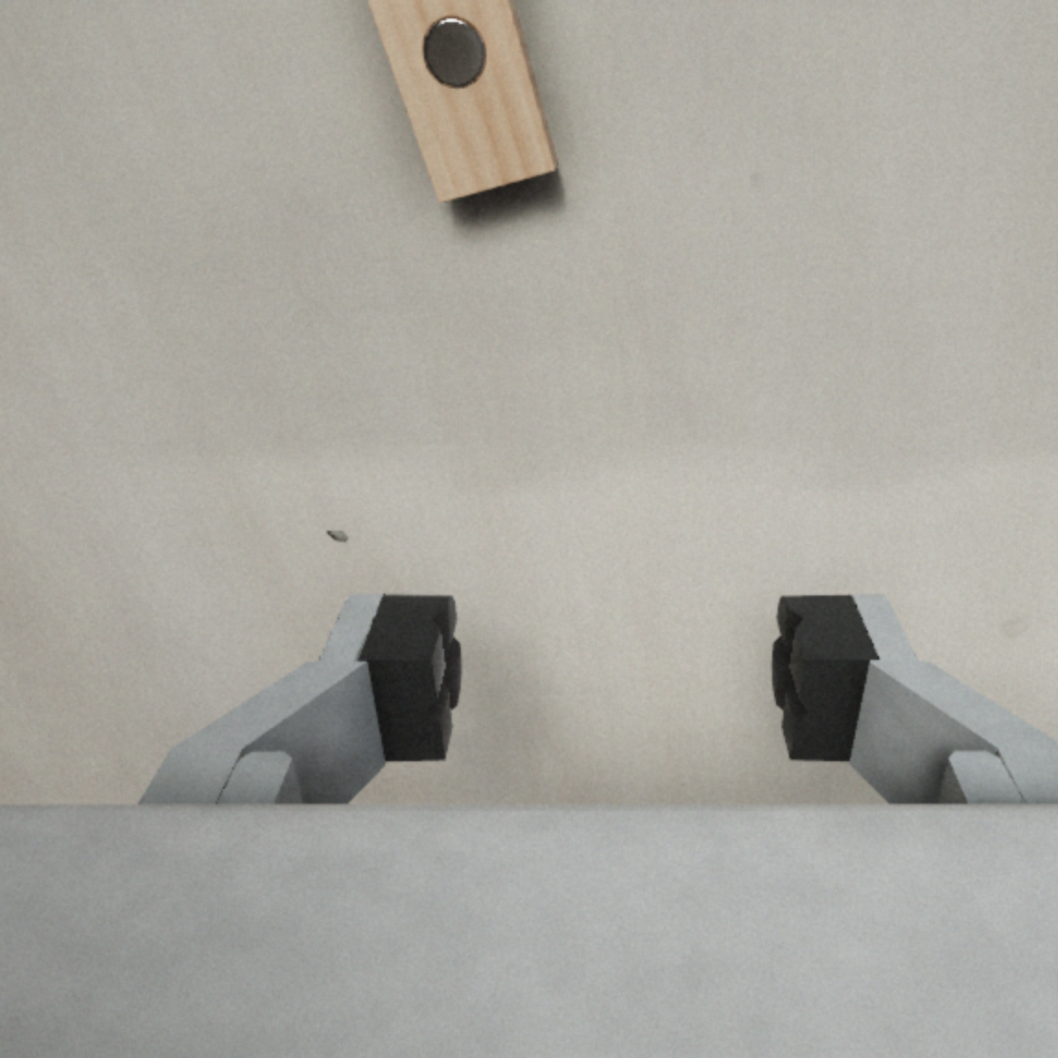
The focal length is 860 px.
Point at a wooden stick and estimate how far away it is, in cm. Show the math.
Position in the image: (472, 139)
Opposite edges: (403, 102), (532, 65)
Span in pixels = sqrt((532 - 403)**2 + (102 - 65)**2) = 134 px
True span ~ 1.8 cm
Depth = focal length * true span / span in pixels = 860 * 1.8 / 134 = 11.6 cm
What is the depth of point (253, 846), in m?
0.073
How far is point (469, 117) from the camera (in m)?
0.118
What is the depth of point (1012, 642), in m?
0.179
